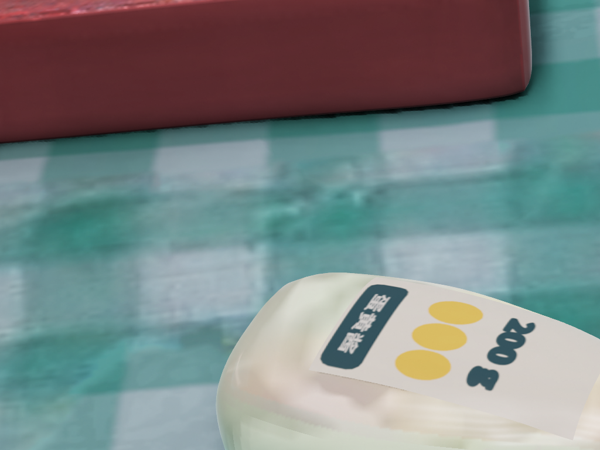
1. How far away from the viewer does the point at (515, 156) sit?
a) 64.4 centimeters
b) 105.7 centimeters
a
2. Please report the distance between the lens and the point at (265, 279).
a) 61.0 centimeters
b) 133.0 centimeters
a
3. What's the camera depth reading for the point at (421, 127)?
a) 66.3 centimeters
b) 106.8 centimeters
a
